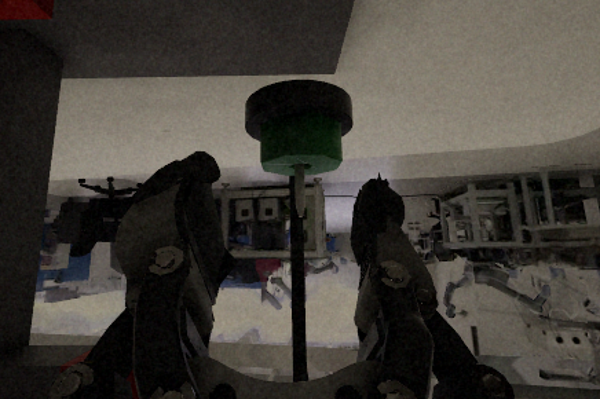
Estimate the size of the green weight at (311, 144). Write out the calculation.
True size ≈ 3.9 cm
Opposite edges: (260, 144), (341, 144)
Size in the image = 341 − 260 = 81 px
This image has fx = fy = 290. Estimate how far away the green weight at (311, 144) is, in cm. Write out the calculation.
Depth = focal length × true size / size in the image = 290 × 3.9 / 81 = 14.0 cm
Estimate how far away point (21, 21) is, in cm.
16.7
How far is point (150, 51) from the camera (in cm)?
19.4
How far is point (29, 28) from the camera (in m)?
0.172
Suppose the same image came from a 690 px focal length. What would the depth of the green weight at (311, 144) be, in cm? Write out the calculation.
Depth = focal length × true size / size in the image = 690 × 3.9 / 81 = 33.2 cm
